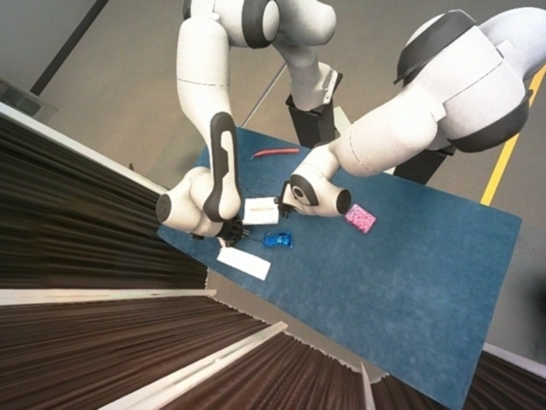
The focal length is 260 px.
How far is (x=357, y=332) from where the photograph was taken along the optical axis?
0.807 metres

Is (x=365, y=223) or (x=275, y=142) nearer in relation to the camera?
(x=365, y=223)

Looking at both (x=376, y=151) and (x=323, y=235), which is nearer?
(x=376, y=151)

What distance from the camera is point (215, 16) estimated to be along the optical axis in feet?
1.659

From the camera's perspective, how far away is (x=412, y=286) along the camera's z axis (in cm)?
80.4

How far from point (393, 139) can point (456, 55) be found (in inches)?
5.18

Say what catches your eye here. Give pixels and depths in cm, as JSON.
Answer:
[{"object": "flat white case", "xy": [249, 218], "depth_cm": 101.7}, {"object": "white bookmark", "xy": [238, 260], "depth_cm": 97.7}]

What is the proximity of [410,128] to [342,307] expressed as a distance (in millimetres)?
638

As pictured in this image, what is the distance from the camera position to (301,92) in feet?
3.298

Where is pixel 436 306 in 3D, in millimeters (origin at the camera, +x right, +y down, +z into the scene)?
(491, 304, 772)

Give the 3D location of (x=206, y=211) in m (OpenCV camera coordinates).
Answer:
(-0.155, 0.016, 0.601)

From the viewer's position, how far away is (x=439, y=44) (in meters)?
0.357

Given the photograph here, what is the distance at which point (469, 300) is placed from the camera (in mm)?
756

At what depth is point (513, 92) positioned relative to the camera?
14.13 inches

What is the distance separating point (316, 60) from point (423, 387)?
106.9 centimetres

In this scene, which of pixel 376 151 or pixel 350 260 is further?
pixel 350 260

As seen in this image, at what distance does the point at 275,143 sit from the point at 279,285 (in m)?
0.572

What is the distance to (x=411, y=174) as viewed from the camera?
3.639 feet
